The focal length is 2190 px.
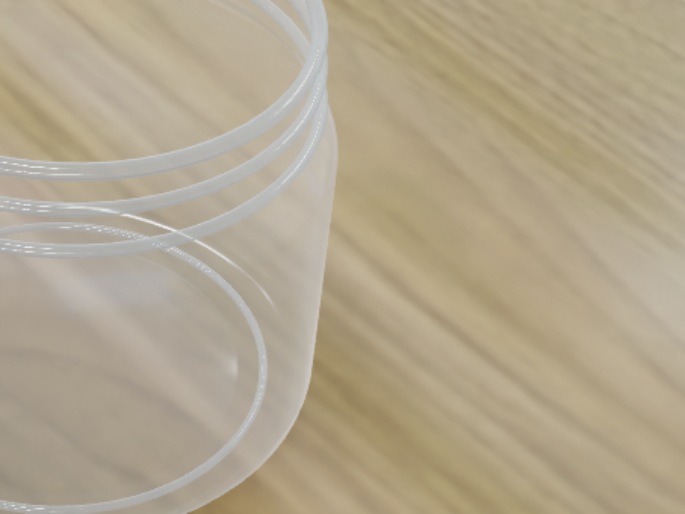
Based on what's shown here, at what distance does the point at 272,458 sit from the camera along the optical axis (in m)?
0.360

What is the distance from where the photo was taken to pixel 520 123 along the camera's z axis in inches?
17.14

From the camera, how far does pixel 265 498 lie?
1.160ft

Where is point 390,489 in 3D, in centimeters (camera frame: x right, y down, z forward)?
(0.8, 3.8, 35.8)

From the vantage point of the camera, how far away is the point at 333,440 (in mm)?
365

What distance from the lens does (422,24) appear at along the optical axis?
0.457 m

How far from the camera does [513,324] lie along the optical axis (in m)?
0.391

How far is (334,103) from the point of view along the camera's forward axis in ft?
1.424

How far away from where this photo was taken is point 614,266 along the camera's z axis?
40.5 cm

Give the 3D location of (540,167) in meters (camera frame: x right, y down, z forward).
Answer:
(0.039, -0.018, 0.425)

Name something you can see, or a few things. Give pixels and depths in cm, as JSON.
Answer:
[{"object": "clear jar", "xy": [61, 185], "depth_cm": 29.8}]
